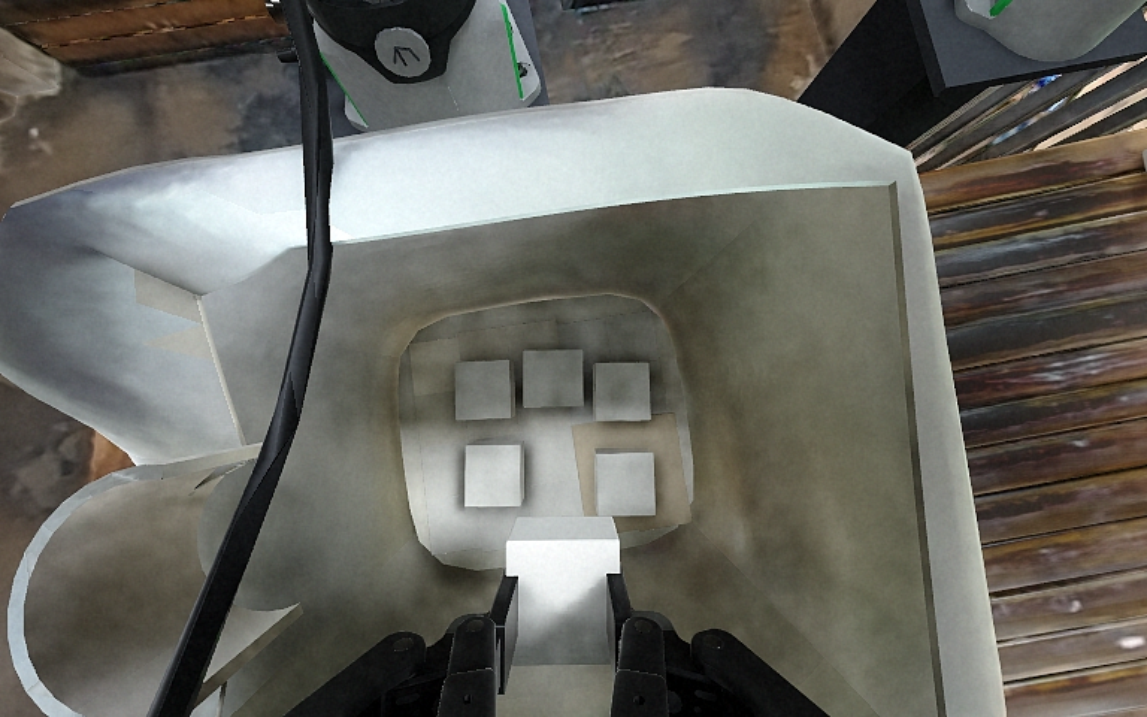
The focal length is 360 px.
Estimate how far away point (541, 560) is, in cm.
14.0
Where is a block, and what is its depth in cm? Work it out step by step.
Location: (477, 396)
Opposite edges: (455, 391), (514, 389)
Apparent size = √((514 - 455)² + (391 - 389)²) = 59 px
Actual size ≈ 4.8 cm
Depth = focal length · actual size / apparent size = 360 · 4.8 / 59 = 29.3 cm
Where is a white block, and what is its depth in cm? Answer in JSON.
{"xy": [569, 563], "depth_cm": 14.0}
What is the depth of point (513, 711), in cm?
18.2
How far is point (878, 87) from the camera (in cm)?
47.5
